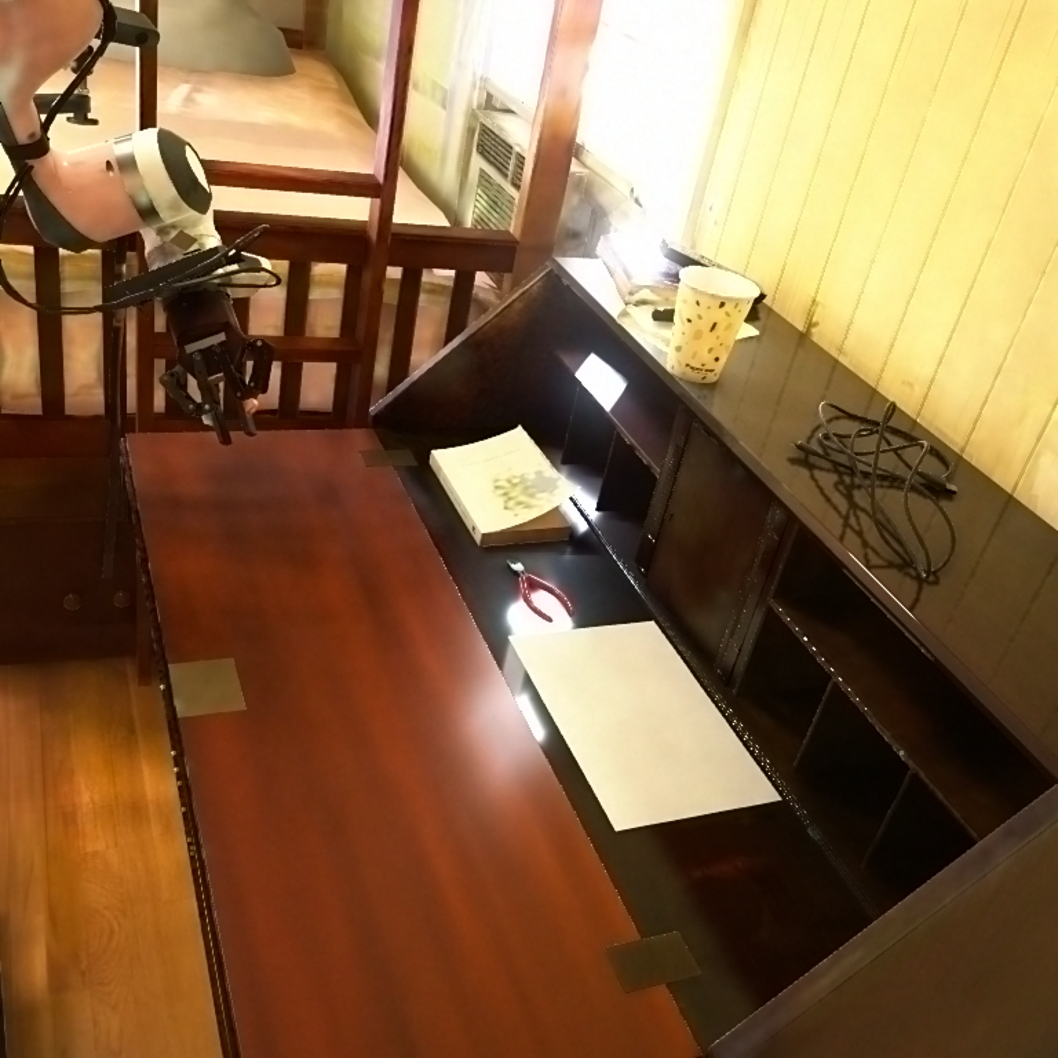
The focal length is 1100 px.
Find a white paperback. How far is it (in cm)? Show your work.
Pixel: (492, 492)
Endpoints: (456, 507), (563, 477)
Apparent size = √((563 − 456)² + (507 − 477)²) = 111 px
Real size ≈ 14.2 cm
Depth = focal length × real size / apparent size = 1100 × 14.2 / 111 = 140.7 cm
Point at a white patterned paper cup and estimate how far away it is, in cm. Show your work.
Pixel: (712, 316)
Endpoints: (705, 382), (721, 270)
Apparent size = √((721 − 705)² + (382 − 270)²) = 113 px
Real size ≈ 13.0 cm
Depth = focal length × real size / apparent size = 1100 × 13.0 / 113 = 126.5 cm
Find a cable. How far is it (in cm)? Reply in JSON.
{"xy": [854, 455], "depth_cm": 108.9}
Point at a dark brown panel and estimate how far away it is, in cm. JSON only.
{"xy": [711, 569], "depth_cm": 121.6}
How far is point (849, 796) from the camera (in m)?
1.090
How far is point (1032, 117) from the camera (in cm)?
113.7
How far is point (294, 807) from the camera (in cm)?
95.3
